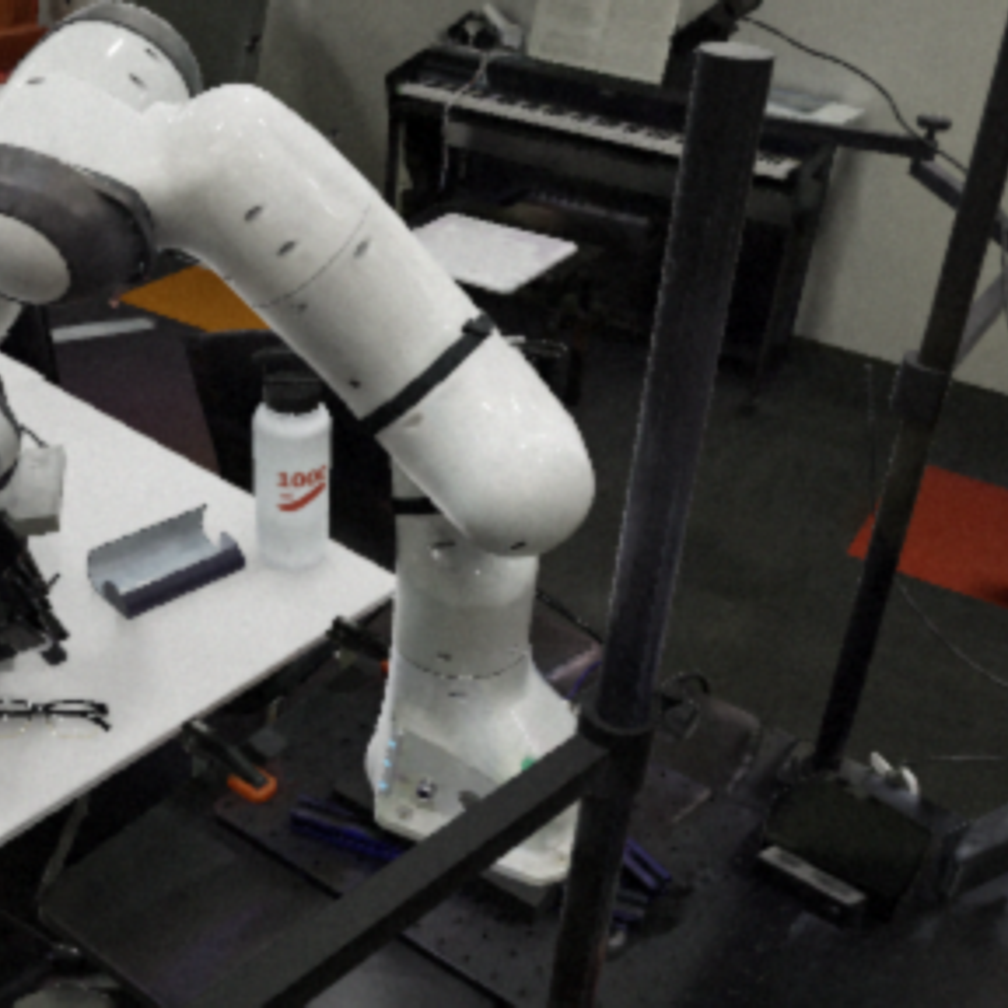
Out of the robot desk at (257, 887) and the white water bottle at (292, 523), the one further from the camera is the white water bottle.
The glasses at (1, 726) is at a depth of 4 ft.
Measured from the camera, the glasses case at (110, 572) is 5 ft away.
